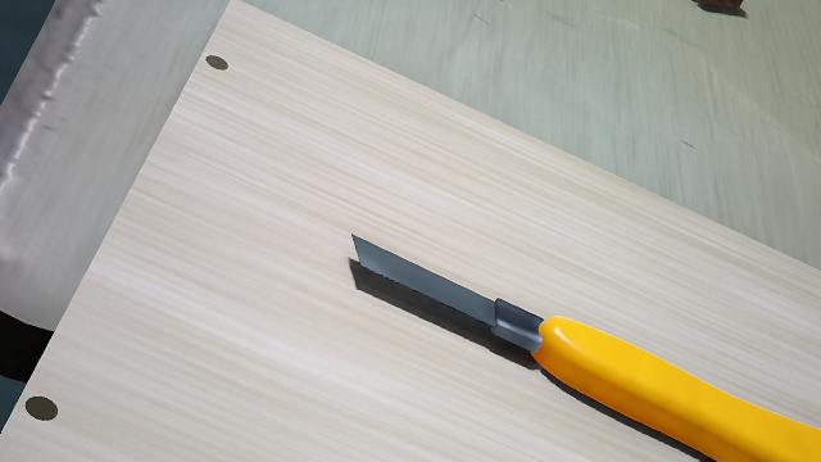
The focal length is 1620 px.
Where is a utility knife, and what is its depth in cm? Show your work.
Pixel: (621, 383)
Endpoints: (568, 386), (594, 328)
Apparent size = √((594 − 568)² + (386 − 328)²) = 64 px
True size ≈ 2.4 cm
Depth = focal length × true size ÷ apparent size = 1620 × 2.4 ÷ 64 = 60.8 cm
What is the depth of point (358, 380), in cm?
54.0
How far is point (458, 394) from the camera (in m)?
0.557
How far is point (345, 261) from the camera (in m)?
0.589
